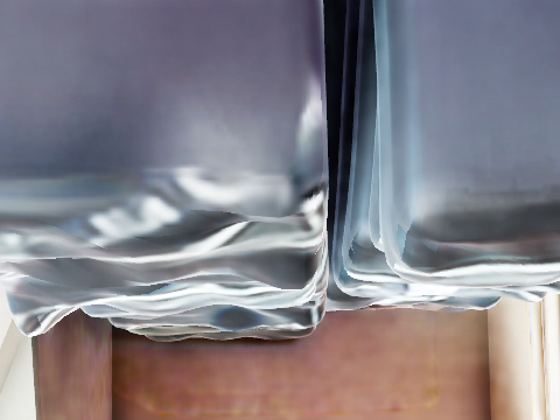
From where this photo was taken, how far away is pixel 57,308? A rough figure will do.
22 cm

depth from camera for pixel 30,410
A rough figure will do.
35 cm

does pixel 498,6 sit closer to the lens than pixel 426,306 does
Yes

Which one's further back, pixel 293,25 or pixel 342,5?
Pixel 342,5

